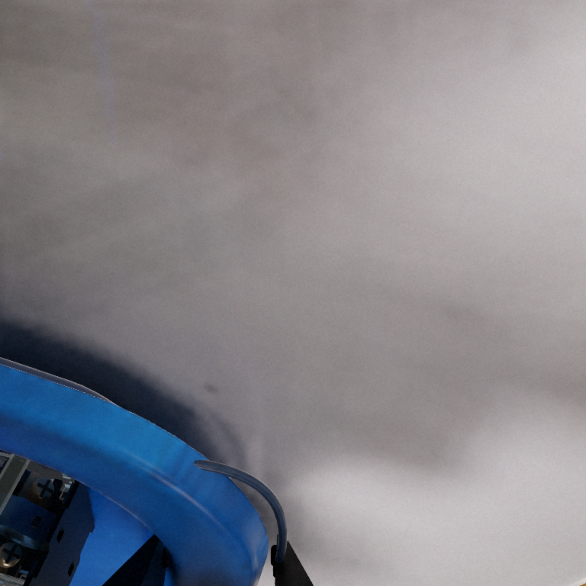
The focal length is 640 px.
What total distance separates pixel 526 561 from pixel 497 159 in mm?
94

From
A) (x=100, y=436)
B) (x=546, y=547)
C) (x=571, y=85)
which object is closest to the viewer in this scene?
(x=571, y=85)

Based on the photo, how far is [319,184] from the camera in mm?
81

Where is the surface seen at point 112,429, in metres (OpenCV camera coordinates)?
(-0.026, 0.019, 0.091)

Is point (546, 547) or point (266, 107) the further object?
point (546, 547)

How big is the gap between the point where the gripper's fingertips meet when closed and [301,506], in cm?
2.2

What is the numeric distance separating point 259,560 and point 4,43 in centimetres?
8.6

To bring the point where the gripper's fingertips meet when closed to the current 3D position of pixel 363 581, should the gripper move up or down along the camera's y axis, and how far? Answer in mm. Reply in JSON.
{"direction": "down", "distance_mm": 22}

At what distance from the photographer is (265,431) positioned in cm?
12.4

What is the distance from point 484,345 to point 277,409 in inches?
1.65

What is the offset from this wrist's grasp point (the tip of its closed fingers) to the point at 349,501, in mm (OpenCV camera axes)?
(26, -6, 7)

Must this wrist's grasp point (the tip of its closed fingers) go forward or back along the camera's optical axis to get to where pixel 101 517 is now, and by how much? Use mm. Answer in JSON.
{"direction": "forward", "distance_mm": 43}

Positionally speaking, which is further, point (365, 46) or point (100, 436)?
point (100, 436)

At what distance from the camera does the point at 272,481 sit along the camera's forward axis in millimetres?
136

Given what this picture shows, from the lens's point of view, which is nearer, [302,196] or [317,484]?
[302,196]

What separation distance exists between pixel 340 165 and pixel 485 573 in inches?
4.07

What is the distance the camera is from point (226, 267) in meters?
0.096

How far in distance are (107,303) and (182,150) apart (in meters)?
0.038

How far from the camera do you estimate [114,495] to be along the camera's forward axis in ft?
0.324

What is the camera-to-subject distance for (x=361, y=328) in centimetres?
9.7

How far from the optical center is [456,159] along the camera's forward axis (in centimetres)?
7.4

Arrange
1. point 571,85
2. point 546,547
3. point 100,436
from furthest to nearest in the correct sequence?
point 546,547 > point 100,436 > point 571,85

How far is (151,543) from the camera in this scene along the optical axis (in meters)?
0.121

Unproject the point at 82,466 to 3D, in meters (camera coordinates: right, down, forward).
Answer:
(-0.031, 0.026, 0.095)

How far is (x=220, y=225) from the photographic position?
9.0 cm

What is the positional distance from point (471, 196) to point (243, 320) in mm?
43

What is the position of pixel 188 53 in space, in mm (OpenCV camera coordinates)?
(-12, -28, 74)
